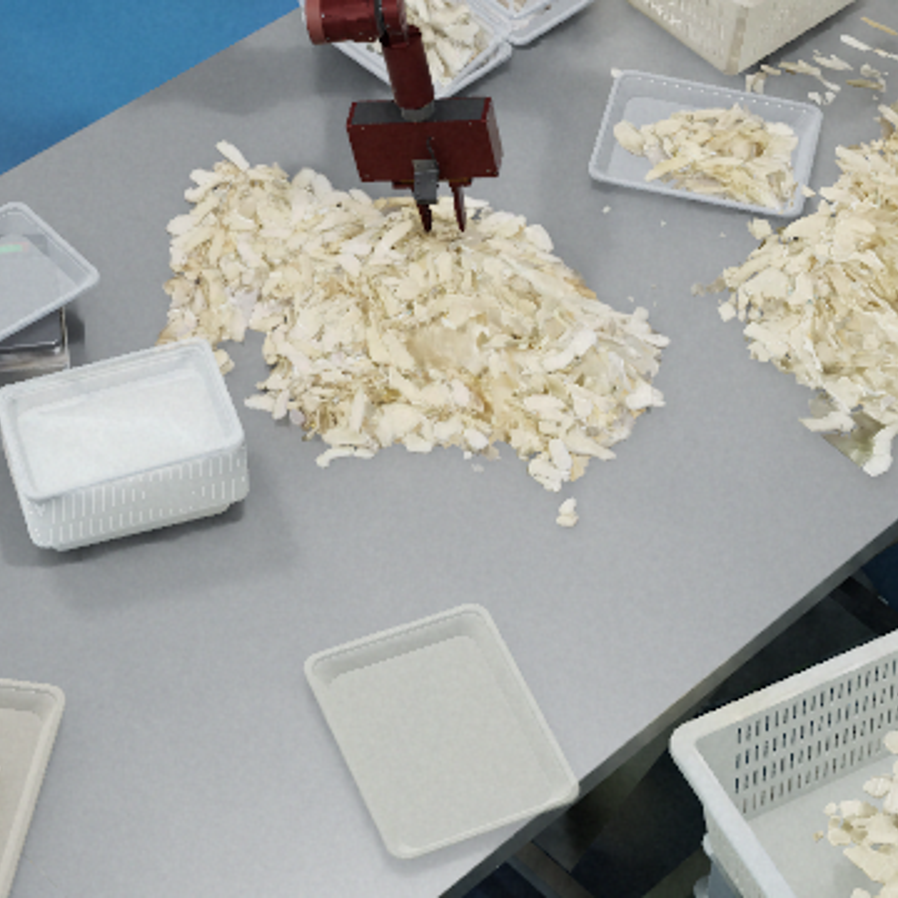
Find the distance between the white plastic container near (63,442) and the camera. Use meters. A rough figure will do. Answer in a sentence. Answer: The image puts the white plastic container near (63,442) at a depth of 2.9 m.
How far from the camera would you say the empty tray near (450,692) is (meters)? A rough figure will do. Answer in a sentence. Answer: From the lens, the empty tray near (450,692) is about 2.9 m away.
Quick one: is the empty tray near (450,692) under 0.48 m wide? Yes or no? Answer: Yes.
